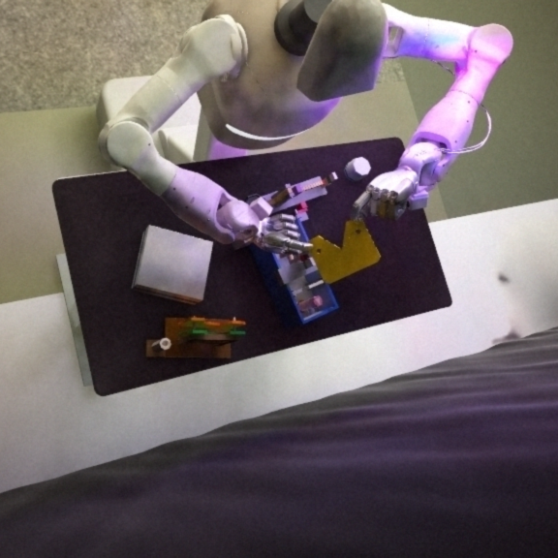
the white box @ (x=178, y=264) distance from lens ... 1.58 m.
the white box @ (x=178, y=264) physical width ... 0.19 m.
